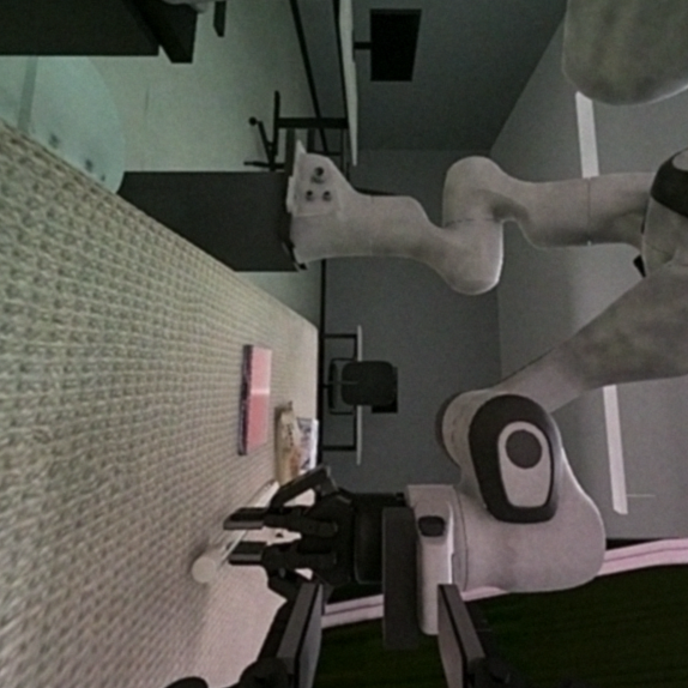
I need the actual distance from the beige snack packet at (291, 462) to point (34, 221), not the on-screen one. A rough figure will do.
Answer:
Around 48 centimetres
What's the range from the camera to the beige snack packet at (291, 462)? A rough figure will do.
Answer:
Around 59 centimetres
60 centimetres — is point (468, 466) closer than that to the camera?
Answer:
Yes
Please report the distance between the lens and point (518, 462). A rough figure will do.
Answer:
Around 31 centimetres
